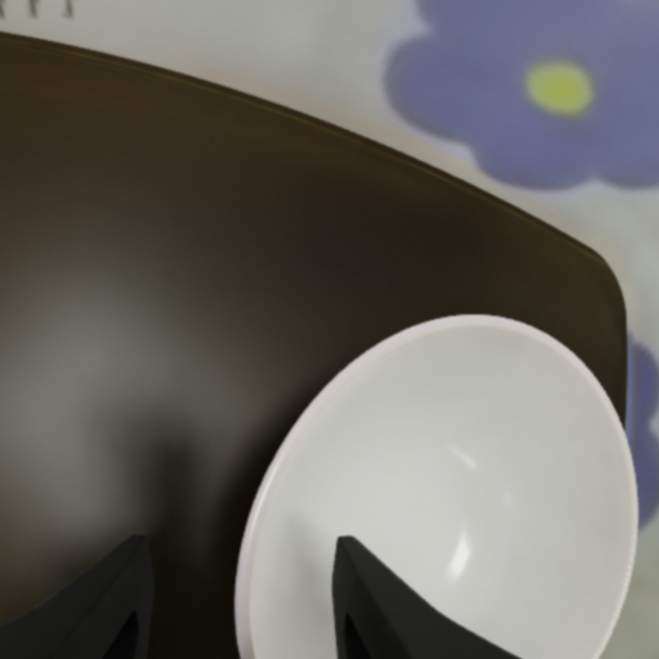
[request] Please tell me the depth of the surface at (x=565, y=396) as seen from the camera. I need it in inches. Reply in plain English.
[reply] 5.0 inches.
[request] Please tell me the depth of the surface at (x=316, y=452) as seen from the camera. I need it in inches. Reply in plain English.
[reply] 5.1 inches.
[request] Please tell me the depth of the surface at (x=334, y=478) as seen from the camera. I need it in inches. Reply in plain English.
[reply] 5.5 inches.
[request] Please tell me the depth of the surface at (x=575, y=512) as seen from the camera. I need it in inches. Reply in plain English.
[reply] 5.2 inches.
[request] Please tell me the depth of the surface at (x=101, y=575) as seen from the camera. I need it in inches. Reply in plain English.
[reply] 2.3 inches.
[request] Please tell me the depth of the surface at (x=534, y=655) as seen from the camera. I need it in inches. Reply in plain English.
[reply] 4.5 inches.
